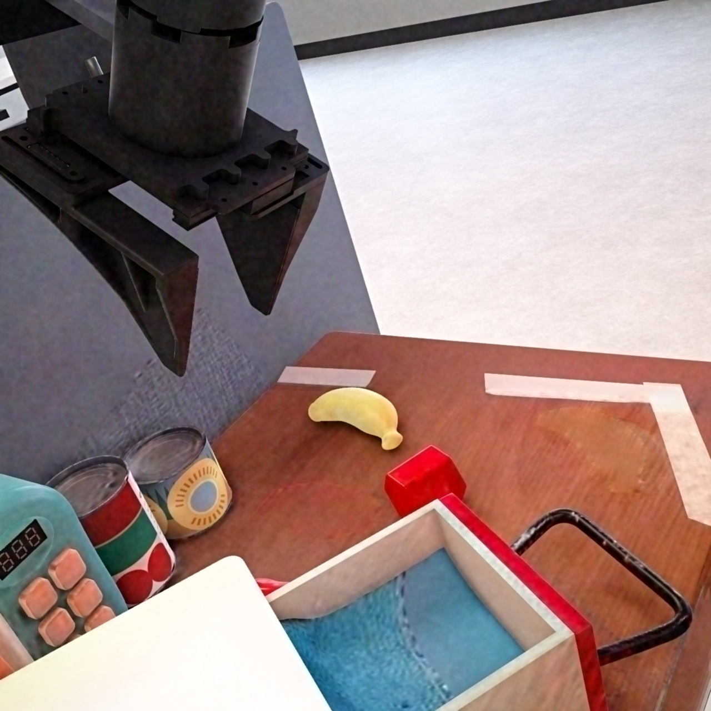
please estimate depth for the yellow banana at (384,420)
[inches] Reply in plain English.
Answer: The camera sees the yellow banana at (384,420) at a depth of 24.2 inches.
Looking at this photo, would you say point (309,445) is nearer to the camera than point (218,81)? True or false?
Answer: False
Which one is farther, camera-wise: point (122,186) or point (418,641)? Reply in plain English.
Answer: Seen from the camera, of point (122,186) and point (418,641) the further one is point (122,186).
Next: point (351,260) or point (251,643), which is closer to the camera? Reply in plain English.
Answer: Point (351,260) and point (251,643) differ in depth, and the closer of them is point (251,643).
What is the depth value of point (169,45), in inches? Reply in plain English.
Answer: The camera sees point (169,45) at a depth of 12.1 inches.
